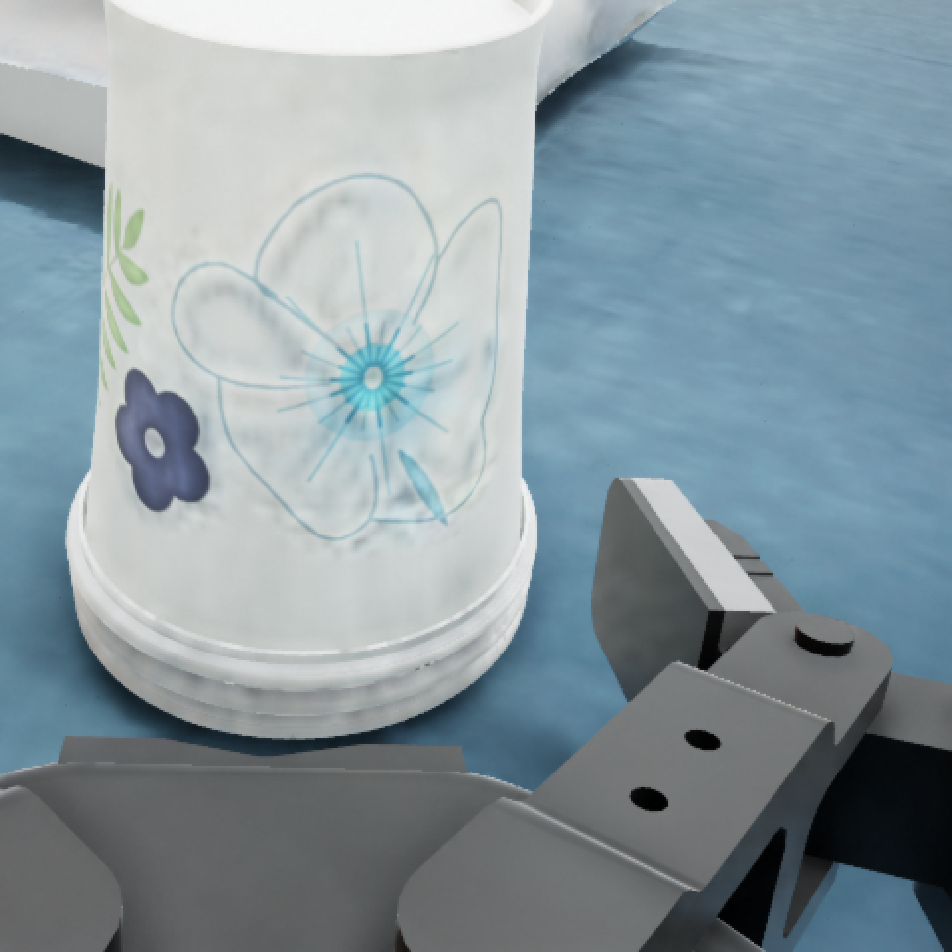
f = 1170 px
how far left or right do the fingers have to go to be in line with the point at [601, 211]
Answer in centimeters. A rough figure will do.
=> right 8 cm
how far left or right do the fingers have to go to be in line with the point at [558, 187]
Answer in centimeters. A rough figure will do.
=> right 7 cm
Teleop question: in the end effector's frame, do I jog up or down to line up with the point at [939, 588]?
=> down
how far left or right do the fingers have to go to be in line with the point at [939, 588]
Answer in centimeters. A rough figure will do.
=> right 11 cm
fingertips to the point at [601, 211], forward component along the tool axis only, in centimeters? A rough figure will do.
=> 16 cm
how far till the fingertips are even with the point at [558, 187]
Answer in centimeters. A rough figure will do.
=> 17 cm
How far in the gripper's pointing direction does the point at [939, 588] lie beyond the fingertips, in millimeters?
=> 27 mm
